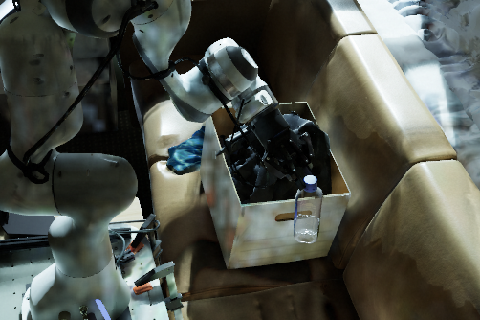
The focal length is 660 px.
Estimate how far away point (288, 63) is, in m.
2.265
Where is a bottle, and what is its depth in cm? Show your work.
Location: (311, 231)
Endpoints: (294, 213), (320, 215)
Size in the image = sqrt((320 - 294)**2 + (215 - 213)**2) = 26 px
Real size ~ 5.7 cm
Depth = focal length * real size / size in the image = 660 * 5.7 / 26 = 144.7 cm
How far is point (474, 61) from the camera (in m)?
2.136
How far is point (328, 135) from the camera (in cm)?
194.1
